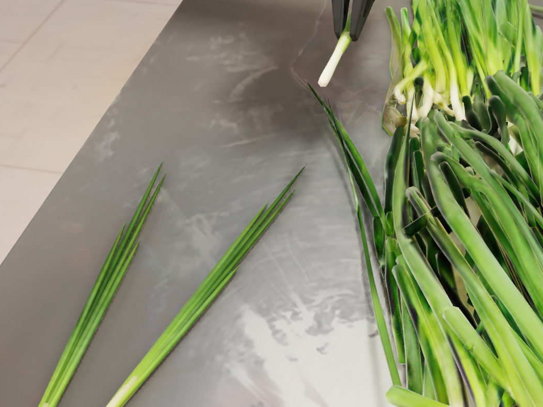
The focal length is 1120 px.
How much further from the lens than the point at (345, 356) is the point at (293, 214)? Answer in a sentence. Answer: The point at (293, 214) is farther by 106 millimeters.
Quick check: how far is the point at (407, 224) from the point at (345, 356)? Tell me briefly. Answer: About 98 millimeters.
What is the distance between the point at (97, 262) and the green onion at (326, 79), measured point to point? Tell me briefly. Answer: Approximately 172 millimeters.
